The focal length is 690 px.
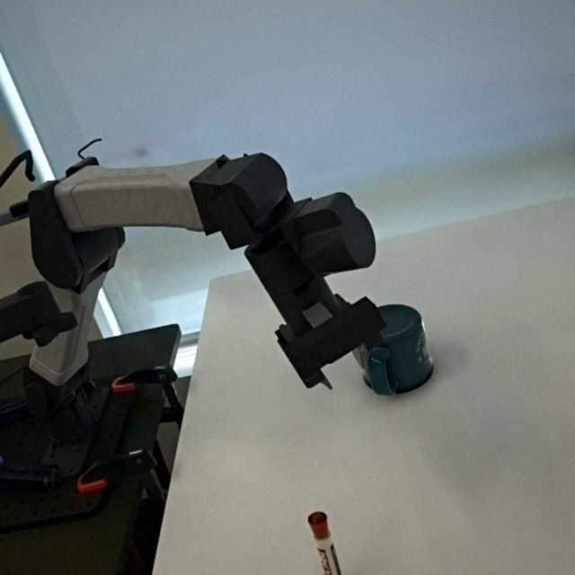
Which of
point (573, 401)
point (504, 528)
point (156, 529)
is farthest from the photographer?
point (156, 529)

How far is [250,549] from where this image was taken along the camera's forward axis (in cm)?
80.4

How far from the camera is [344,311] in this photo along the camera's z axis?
0.633 metres

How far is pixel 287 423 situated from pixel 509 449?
0.307m

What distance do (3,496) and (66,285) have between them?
366 mm

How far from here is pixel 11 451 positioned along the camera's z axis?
3.411 ft

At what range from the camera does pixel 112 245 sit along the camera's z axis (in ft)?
2.658

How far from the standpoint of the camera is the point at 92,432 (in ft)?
3.357

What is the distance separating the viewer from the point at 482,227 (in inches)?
53.11

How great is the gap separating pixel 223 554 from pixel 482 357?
0.460 meters

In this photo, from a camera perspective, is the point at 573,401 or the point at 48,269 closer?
the point at 48,269

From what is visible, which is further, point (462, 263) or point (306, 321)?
point (462, 263)

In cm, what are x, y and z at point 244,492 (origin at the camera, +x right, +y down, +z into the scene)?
(-5.5, 26.3, 88.5)

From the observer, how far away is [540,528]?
28.79 inches

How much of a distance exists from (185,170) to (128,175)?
68 millimetres

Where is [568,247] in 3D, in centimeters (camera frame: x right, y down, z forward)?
(49.1, -7.0, 120.7)

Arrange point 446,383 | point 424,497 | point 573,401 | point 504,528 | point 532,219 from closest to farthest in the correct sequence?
1. point 504,528
2. point 424,497
3. point 573,401
4. point 446,383
5. point 532,219

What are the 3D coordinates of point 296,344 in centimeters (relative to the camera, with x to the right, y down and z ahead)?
(0.9, 5.2, 62.5)

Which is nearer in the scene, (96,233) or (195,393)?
(96,233)

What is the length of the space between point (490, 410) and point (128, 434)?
51.9 centimetres

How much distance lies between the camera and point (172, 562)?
815 millimetres

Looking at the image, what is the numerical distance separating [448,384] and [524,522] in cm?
25.7

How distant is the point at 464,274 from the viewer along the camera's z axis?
1.215 metres
